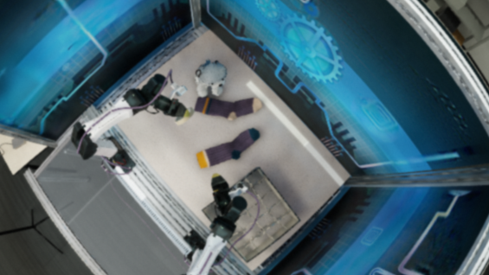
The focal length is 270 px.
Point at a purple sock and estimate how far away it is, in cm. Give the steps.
Position in the image: (241, 140)
Edges: (199, 164), (259, 136)
Apparent size = sqrt((259 - 199)^2 + (164 - 136)^2) = 66 px
Real size: about 31.9 cm
Distance from the camera = focal length * real size / apparent size = 270 * 31.9 / 66 = 130.5 cm
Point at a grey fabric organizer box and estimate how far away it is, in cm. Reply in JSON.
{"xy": [283, 230], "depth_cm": 119.5}
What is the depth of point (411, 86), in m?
0.601
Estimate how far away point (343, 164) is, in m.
1.313
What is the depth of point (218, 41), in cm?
136.0
